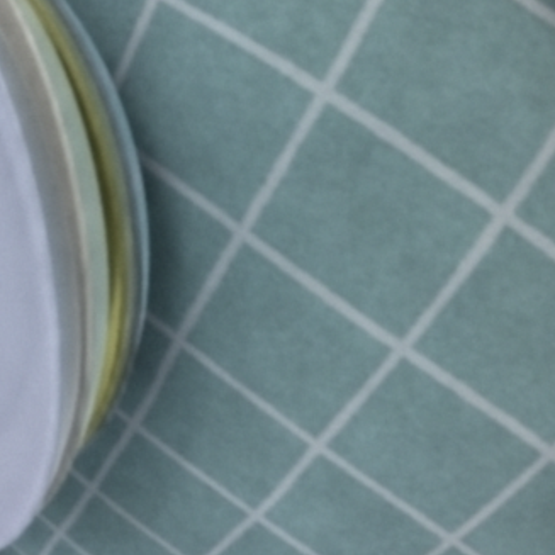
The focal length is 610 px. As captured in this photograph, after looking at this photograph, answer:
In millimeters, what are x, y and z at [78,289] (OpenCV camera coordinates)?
(-38, 3, 113)

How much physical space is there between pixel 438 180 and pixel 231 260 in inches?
2.17

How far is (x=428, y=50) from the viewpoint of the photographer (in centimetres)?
12.0

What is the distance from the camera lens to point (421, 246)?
13.6 centimetres

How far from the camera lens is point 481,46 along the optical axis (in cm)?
11.6

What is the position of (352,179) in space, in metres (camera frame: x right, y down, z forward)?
(0.017, -0.022, 0.136)

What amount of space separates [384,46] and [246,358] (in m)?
0.086

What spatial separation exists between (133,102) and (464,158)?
82mm

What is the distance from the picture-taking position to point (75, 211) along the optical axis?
106mm

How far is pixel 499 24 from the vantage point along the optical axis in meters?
0.113

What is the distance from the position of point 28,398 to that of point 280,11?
0.110 m

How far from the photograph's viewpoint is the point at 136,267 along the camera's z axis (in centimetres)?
13.5

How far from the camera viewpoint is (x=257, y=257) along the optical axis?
15.1 centimetres

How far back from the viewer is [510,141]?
0.121 metres

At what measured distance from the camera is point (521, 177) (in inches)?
4.84

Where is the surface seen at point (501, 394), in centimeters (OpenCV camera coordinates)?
(5.4, 2.8, 14.1)

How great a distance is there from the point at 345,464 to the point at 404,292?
0.053 meters
